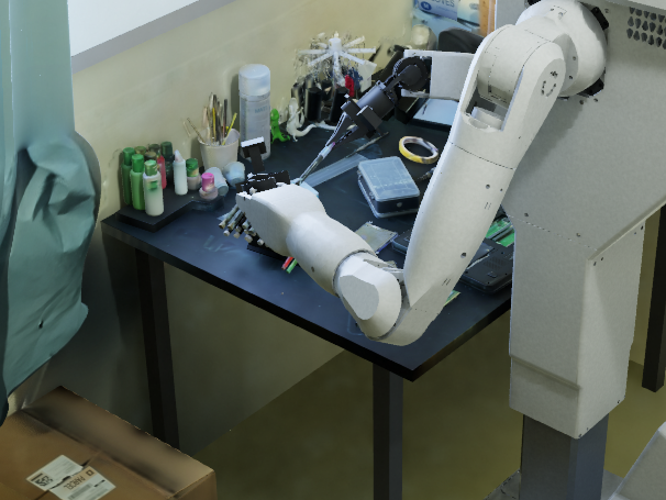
Find the depth of the white keychain stand at x=335, y=51. 3.52 metres
Is the tape roll at x=428, y=144 nearer than 2 metres to the camera or not? (yes/no) no
How far does the camera sit from the cup at x=221, y=152? 3.32 metres
I want to know how far the point at x=432, y=373 is from the camera. 4.03 metres
Identify the one closer to the camera: the paint bottle at x=129, y=153 or the point at x=357, y=258. the point at x=357, y=258
which of the point at x=56, y=128 and the point at x=320, y=385 does the camera see from farther away the point at x=320, y=385
Between the point at x=357, y=258 and the paint bottle at x=129, y=153, how far is it? 0.80 metres
